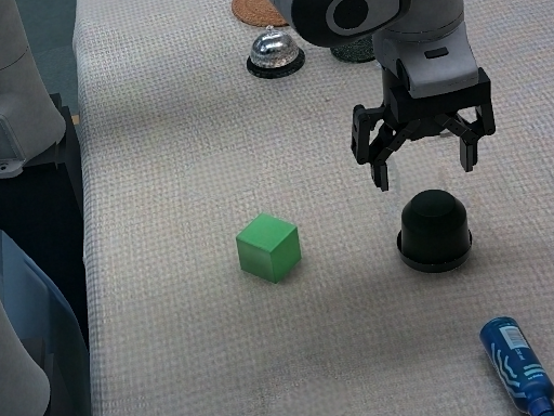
Input: I'm curious how wide the green cube block at 275,257 is.
Options: 0.3 ft | 0.2 ft
Output: 0.3 ft
Input: Distance of the blue bottle at 524,390 from the lens?
Options: 3.5 ft | 7.6 ft
Output: 3.5 ft
Input: Confirm or deny: the black dice cup at 430,220 is wider than 0.47 ft.
Options: No | Yes
Output: No
Input: What's the depth to the silver call bell at 268,57?
Options: 5.3 ft | 11.6 ft | 25.2 ft | 54.9 ft
Output: 5.3 ft
Input: I'm wondering whether the silver call bell at 268,57 is less wide than 0.45 ft.
Options: Yes | No
Output: Yes
